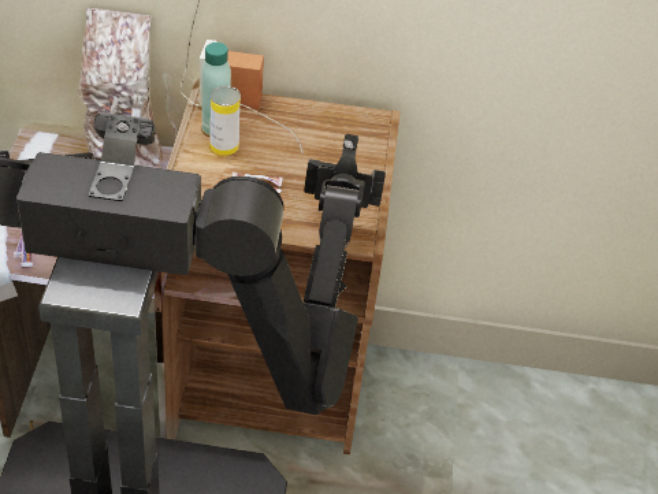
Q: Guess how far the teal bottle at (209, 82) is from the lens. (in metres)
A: About 2.33 metres from the camera.
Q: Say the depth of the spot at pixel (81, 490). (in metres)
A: 2.16 metres from the camera.
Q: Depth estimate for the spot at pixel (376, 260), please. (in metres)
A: Maybe 2.25 metres.
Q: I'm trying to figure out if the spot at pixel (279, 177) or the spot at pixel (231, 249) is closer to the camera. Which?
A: The spot at pixel (231, 249) is nearer the lens.
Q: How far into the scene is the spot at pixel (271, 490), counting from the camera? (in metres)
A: It's about 2.55 metres away.
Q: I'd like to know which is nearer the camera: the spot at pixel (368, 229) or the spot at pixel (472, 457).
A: The spot at pixel (368, 229) is nearer the lens.
